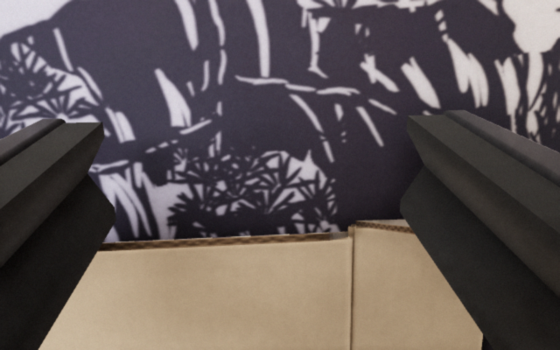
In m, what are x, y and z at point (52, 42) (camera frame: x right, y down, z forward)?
(-0.056, -0.033, 0.120)

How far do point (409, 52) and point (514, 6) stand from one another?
0.094ft

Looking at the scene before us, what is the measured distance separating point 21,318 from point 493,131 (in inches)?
3.08

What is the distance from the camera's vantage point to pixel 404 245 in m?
0.138

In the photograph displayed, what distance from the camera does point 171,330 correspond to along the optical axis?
0.467 feet

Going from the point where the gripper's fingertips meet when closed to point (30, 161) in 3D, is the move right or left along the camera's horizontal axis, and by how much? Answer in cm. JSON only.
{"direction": "left", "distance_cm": 3.3}

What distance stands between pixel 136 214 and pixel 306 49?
0.064 m

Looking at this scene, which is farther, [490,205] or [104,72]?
[104,72]

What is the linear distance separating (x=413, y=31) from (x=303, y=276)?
7.3 centimetres

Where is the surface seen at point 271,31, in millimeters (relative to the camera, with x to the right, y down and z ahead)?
(-2, -36, 122)

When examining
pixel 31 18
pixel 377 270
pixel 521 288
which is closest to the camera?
pixel 521 288

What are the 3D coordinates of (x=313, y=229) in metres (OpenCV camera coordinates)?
(0.010, 0.015, 0.138)

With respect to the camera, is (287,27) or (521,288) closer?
(521,288)

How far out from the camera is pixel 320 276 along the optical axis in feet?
0.459

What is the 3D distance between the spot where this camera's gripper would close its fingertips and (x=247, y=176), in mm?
25

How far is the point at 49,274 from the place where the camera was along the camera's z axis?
0.242 feet

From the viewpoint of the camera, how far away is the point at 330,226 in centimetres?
13.8

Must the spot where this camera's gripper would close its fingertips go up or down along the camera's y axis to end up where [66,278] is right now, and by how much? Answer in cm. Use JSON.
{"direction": "down", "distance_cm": 2.0}

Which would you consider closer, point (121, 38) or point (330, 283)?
point (121, 38)

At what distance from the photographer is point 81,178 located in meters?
0.096

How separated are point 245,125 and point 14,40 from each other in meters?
0.060

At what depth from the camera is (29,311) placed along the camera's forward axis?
0.066 m

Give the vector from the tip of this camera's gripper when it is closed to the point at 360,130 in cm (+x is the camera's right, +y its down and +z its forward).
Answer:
(2.7, -0.8, 2.2)

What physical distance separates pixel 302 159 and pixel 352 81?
0.024 m

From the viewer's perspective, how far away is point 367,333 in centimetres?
14.6

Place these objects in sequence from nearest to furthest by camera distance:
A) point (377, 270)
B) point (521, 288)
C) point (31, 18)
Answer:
1. point (521, 288)
2. point (31, 18)
3. point (377, 270)

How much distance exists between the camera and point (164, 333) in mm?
143
